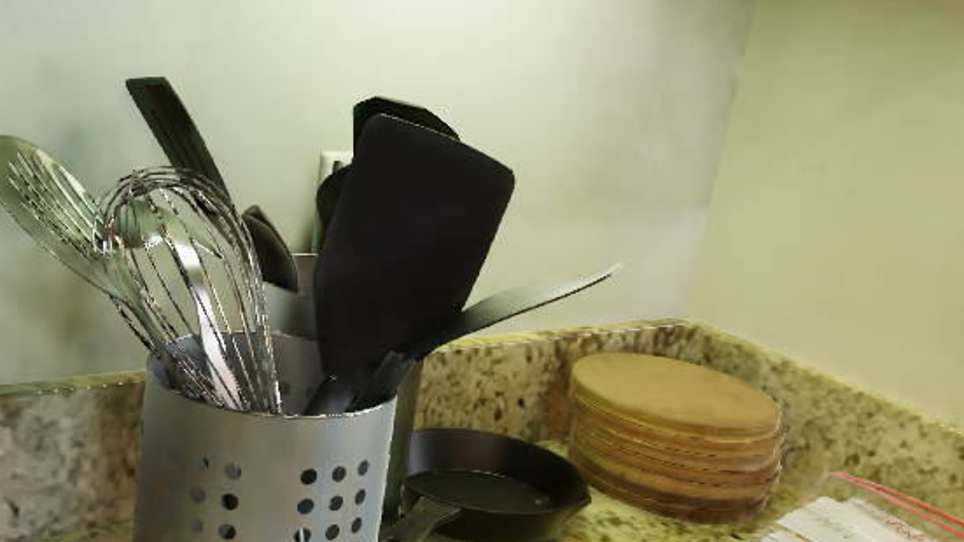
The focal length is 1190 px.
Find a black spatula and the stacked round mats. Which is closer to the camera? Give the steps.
Black spatula: pixel (380, 303), depth ≈ 58.6 cm
Stacked round mats: pixel (702, 389), depth ≈ 101.6 cm
Depths: 58.6 < 101.6
Closer: black spatula
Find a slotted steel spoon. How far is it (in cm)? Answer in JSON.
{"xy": [0, 149], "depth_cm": 52.9}
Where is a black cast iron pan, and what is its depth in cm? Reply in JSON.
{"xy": [506, 471], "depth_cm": 95.9}
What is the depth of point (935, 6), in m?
0.952
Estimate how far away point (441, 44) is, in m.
0.846
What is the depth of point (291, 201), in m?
0.809
